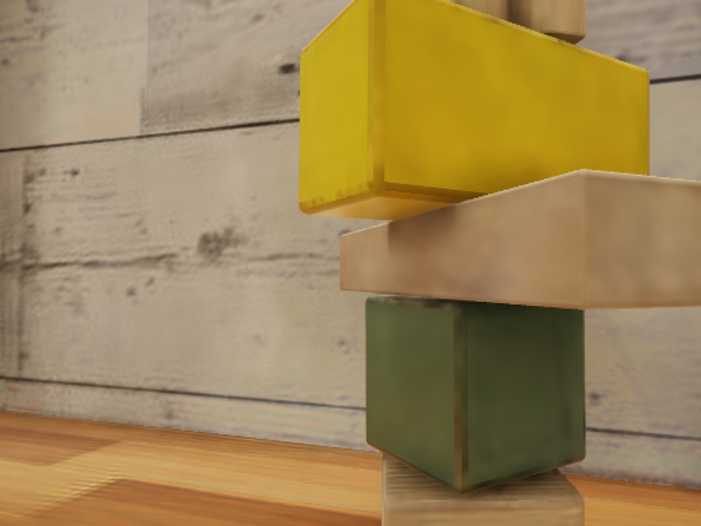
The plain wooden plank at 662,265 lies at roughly fifty-two millimetres from the camera.
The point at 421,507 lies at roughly seventy-eight millimetres from the camera.
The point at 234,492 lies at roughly one hundred fifty-nine millimetres from the camera.
